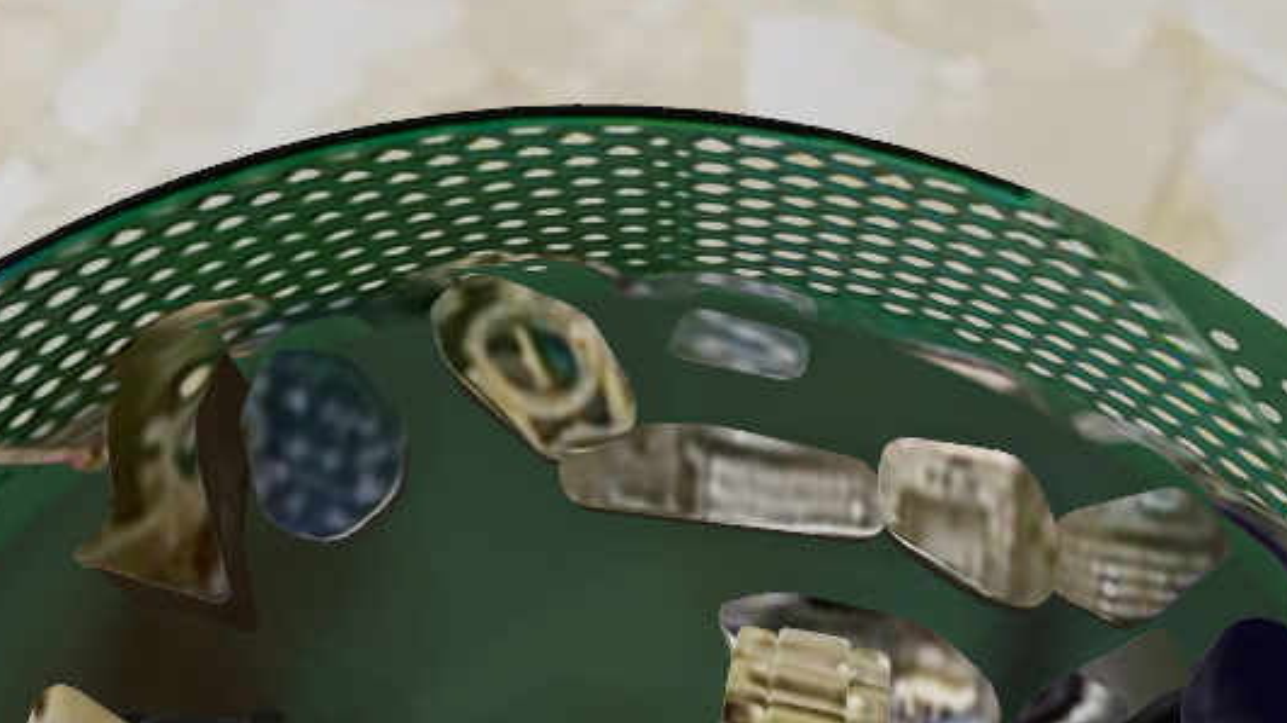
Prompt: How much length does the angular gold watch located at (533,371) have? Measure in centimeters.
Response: 3.1 cm.

